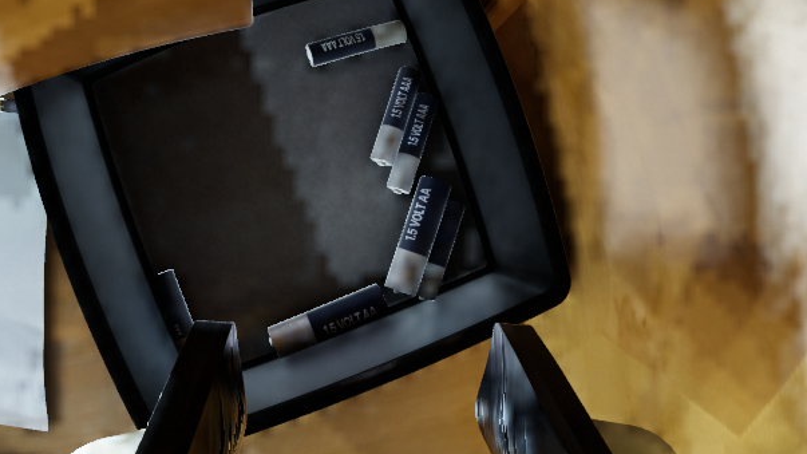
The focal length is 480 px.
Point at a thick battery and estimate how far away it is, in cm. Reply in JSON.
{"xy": [428, 212], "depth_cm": 19.3}
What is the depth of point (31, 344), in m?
0.194
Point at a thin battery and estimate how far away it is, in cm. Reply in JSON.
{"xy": [169, 304], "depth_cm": 18.6}
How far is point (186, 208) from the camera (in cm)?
19.3
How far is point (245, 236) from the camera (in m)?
0.197
